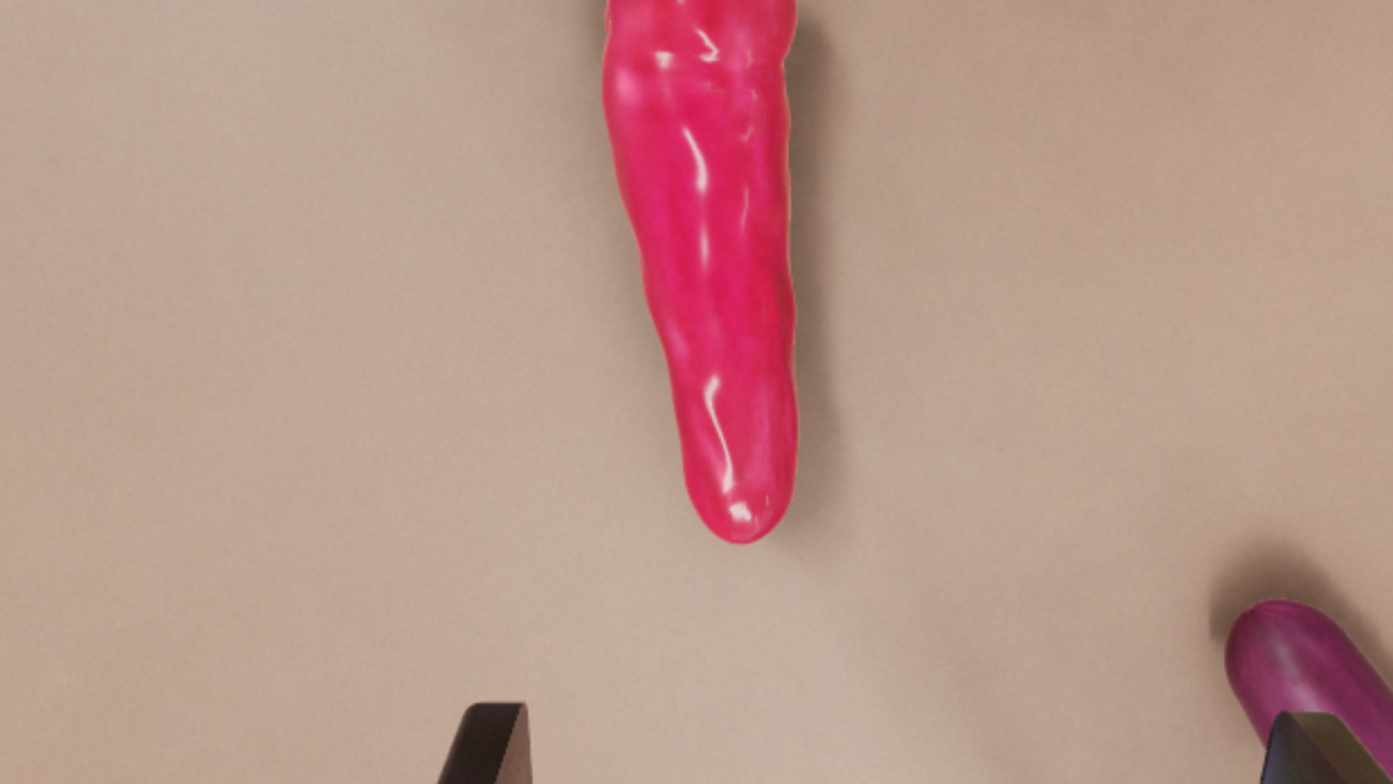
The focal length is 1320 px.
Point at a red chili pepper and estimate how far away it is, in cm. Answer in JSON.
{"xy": [693, 86], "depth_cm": 28.2}
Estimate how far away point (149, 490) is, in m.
0.351
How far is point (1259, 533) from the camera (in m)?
0.363
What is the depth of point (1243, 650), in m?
0.350
